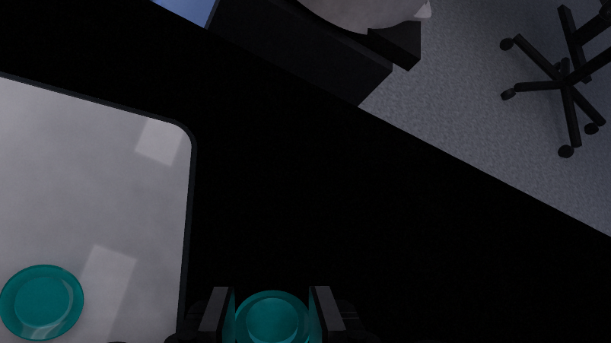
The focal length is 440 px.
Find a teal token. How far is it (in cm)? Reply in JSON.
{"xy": [24, 300], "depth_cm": 16.2}
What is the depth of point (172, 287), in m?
0.194
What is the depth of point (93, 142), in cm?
20.5
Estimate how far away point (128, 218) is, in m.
0.198
